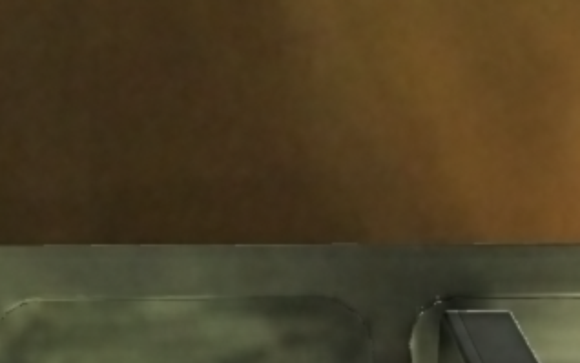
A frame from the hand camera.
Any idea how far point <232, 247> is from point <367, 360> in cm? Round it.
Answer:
~2 cm
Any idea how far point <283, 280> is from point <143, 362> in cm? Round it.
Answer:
~2 cm
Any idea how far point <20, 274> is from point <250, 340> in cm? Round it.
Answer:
~3 cm
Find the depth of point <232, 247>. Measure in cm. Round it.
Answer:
~13 cm
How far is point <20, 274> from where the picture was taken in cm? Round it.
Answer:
~13 cm
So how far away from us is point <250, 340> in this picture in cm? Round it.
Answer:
~14 cm
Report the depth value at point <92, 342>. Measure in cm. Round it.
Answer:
~14 cm
